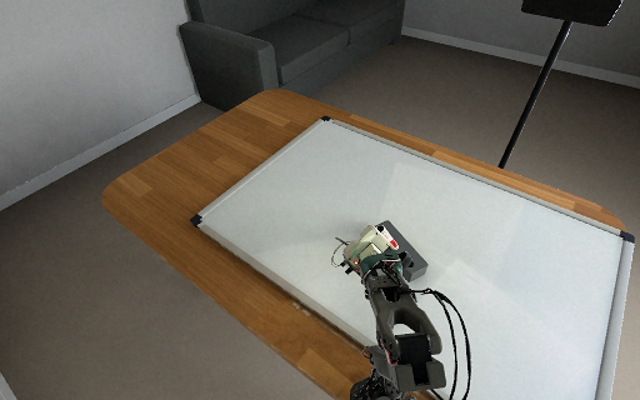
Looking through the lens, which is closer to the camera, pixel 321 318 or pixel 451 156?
pixel 321 318

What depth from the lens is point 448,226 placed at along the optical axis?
0.827 m

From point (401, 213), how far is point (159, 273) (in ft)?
4.236

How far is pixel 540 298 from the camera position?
69.2 centimetres

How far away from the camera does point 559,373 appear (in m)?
0.594

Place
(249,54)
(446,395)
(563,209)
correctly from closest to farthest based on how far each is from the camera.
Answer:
(446,395), (563,209), (249,54)

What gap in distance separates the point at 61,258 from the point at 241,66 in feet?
4.778

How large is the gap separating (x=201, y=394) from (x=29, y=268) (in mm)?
1151

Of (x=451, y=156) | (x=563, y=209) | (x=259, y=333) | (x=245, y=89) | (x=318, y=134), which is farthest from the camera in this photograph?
(x=245, y=89)

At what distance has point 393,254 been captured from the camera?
21.24 inches

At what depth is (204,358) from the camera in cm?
135.4

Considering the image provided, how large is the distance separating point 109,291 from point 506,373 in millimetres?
1637

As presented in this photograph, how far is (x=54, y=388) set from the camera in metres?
1.296

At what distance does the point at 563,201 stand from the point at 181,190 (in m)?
1.024

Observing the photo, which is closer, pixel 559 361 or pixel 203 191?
pixel 559 361

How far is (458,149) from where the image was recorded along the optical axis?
7.255 ft

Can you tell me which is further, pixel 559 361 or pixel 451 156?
pixel 451 156

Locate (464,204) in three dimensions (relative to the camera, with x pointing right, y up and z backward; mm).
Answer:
(373, -11, -876)

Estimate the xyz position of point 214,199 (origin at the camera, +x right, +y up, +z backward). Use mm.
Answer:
(-289, 2, -928)

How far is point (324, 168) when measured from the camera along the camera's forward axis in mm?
992

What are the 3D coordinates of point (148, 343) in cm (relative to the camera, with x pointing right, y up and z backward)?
(-71.2, -59.3, -140.3)

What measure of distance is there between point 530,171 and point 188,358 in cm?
208.2

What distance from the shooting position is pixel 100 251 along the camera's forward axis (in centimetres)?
173.5
